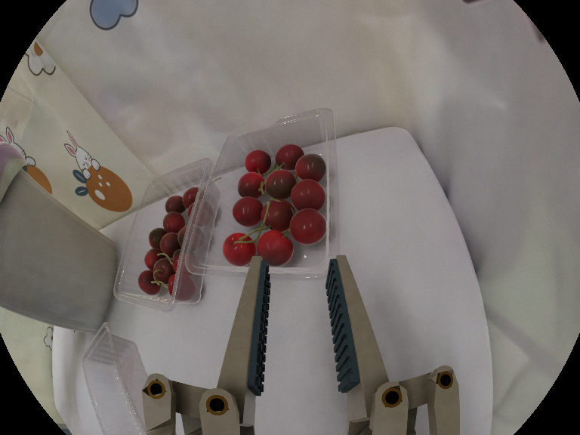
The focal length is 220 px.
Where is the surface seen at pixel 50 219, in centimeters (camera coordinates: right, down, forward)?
(-34.5, 0.3, 17.1)

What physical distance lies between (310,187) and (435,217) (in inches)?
4.52

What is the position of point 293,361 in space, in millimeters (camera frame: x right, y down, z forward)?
(3, 113, 143)

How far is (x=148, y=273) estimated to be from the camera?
20.6 cm

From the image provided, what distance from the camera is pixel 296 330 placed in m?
0.155

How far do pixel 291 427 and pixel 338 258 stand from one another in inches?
5.97

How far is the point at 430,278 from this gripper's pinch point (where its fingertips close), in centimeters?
11.5

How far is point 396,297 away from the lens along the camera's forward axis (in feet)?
0.464

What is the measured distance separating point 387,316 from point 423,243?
0.066 metres

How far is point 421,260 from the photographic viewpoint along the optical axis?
147mm

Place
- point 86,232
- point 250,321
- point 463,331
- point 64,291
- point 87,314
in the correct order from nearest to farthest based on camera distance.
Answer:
point 250,321
point 463,331
point 64,291
point 87,314
point 86,232

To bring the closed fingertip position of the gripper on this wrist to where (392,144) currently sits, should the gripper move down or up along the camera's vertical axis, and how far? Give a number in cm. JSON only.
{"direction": "up", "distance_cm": 10.7}

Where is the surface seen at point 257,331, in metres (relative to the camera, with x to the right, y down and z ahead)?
(-0.011, 0.037, 0.063)

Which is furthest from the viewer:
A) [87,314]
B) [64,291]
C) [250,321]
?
[87,314]

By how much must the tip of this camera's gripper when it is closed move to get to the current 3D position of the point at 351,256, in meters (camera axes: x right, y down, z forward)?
(0.047, 0.006, 0.074)

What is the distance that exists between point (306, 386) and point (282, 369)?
0.024 m

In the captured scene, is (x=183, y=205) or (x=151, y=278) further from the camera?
(x=183, y=205)

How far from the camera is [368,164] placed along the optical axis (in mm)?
209

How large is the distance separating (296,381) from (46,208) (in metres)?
0.389

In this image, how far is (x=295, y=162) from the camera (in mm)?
217

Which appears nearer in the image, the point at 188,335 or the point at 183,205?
the point at 188,335

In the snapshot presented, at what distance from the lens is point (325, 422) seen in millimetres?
108

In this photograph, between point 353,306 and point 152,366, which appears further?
point 152,366

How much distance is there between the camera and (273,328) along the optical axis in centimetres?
16.2

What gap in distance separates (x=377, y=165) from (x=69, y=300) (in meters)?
0.449

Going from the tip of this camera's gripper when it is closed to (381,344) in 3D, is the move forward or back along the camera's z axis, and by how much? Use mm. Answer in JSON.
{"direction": "forward", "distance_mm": 32}

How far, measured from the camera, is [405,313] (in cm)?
13.3
